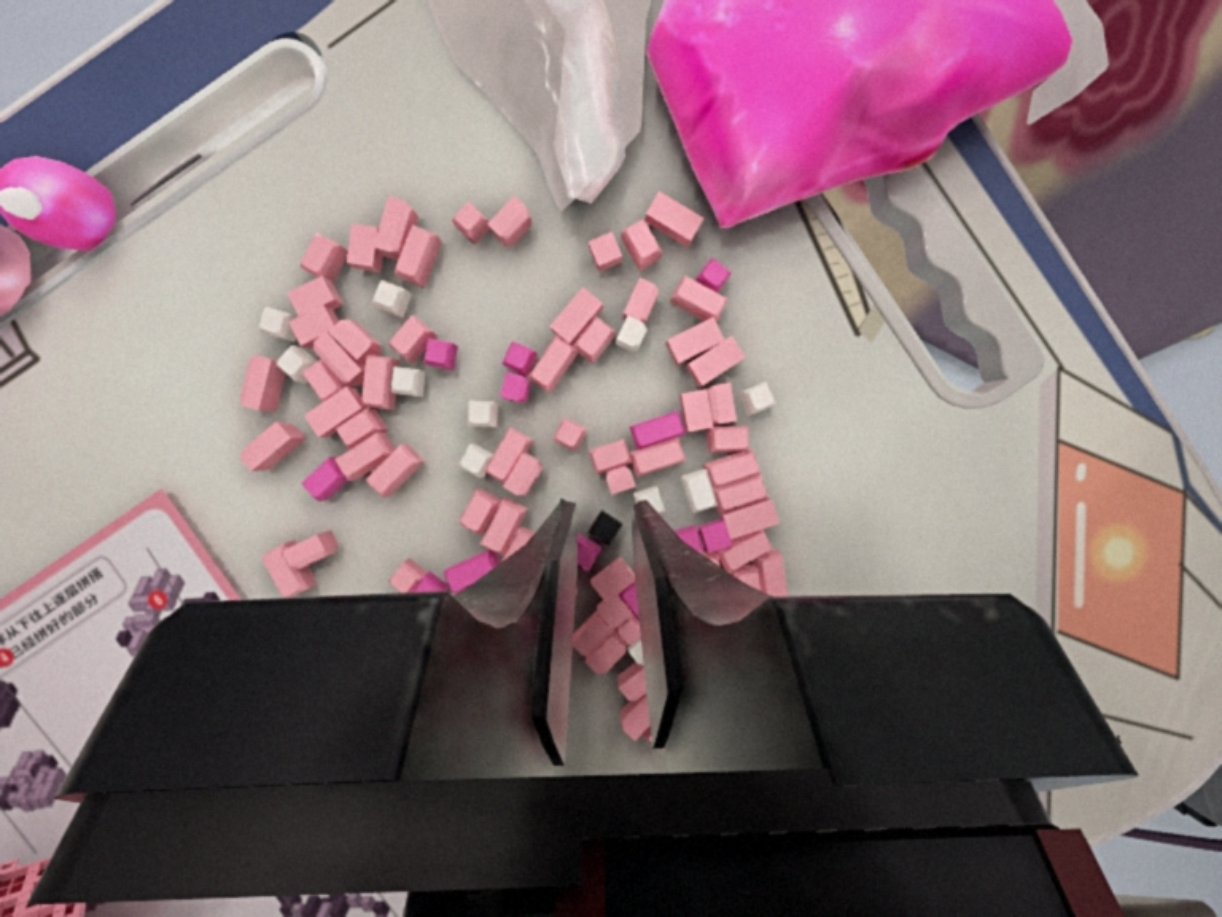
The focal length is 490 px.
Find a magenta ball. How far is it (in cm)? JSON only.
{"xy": [31, 204], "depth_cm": 14.2}
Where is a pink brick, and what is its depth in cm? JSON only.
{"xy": [556, 368], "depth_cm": 15.6}
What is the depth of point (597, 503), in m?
0.17
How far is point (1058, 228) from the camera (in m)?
0.37
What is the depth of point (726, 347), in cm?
15.6
